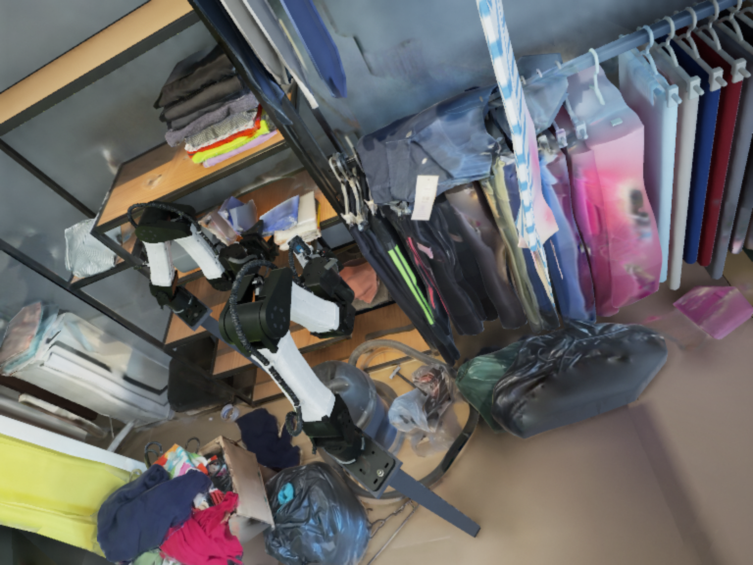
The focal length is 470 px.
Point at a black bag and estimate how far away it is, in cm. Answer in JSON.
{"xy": [588, 363], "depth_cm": 159.4}
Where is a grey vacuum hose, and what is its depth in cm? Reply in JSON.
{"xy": [361, 348], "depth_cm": 203.5}
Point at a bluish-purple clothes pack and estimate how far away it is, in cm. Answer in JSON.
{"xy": [276, 221], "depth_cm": 142.5}
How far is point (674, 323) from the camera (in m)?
1.740
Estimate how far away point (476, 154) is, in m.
1.140
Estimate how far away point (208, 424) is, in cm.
242.1
